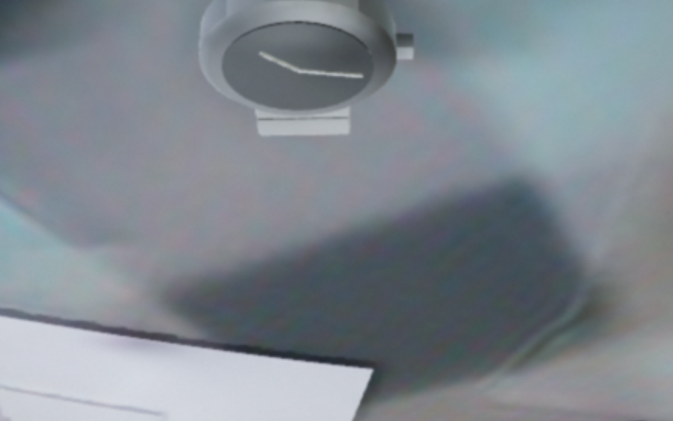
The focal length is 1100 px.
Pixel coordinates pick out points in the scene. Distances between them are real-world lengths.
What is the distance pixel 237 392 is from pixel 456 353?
0.228ft

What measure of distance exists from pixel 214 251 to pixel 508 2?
4.23 inches

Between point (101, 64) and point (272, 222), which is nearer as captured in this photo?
point (101, 64)

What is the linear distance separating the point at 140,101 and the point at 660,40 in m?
0.101

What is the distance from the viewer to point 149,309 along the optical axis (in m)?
0.298

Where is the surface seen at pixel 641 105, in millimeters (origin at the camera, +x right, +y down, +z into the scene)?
(62, -21, 225)

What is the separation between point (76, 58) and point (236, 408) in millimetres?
175

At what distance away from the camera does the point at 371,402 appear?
36.1cm

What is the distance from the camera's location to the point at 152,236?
26.5 cm

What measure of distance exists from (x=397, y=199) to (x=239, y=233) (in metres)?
0.040

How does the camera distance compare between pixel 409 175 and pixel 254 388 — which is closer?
pixel 409 175

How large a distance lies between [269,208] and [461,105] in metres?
0.056

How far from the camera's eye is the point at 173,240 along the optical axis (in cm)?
26.7

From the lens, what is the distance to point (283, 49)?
166 millimetres

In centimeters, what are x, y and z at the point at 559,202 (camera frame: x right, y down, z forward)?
(5.2, -0.2, 25.9)

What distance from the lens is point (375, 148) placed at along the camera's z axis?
23.8 cm

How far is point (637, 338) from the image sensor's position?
327 millimetres

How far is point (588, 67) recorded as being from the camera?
0.703 feet

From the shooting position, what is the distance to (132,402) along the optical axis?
352mm

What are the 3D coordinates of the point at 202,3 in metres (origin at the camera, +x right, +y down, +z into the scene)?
(-0.024, -0.037, 0.196)

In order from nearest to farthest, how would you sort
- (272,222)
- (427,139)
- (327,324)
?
(427,139), (272,222), (327,324)

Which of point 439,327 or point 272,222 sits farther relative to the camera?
point 439,327

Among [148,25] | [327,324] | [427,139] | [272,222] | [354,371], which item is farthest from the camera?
[354,371]
